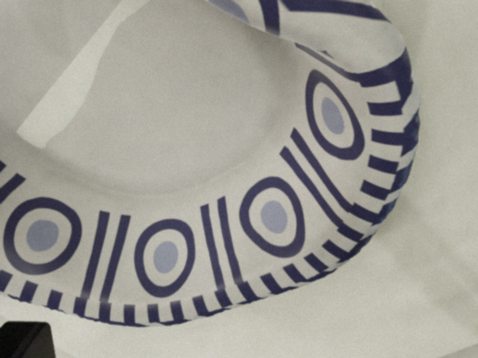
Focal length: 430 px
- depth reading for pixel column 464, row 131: 12.8 centimeters
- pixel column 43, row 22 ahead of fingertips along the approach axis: 4.9 centimeters
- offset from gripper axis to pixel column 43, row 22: Left by 6.5 centimeters, up by 6.5 centimeters
